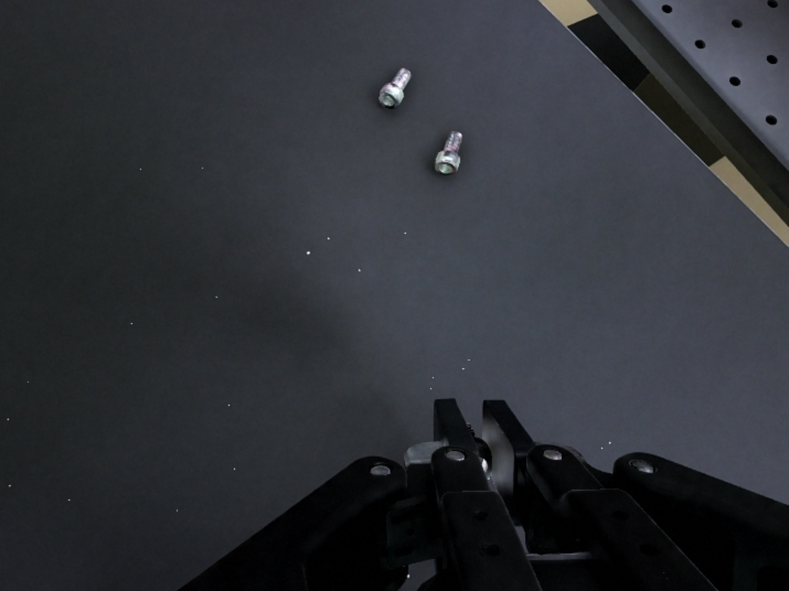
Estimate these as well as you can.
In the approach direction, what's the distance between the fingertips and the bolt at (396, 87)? Roughly 4.6 in ahead of the tips.
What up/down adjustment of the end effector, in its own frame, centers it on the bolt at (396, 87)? Estimate: 5.6 in up.
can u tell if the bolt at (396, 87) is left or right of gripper My answer: left.
